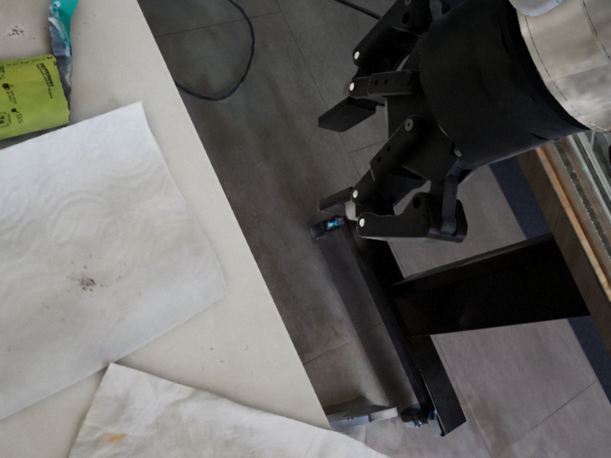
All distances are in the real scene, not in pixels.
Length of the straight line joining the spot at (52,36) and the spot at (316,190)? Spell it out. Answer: One hundred eight centimetres.
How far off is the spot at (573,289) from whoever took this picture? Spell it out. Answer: Eighty-seven centimetres.
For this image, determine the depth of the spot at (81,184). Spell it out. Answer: Forty-three centimetres.
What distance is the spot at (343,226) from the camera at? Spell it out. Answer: One hundred thirty-six centimetres.
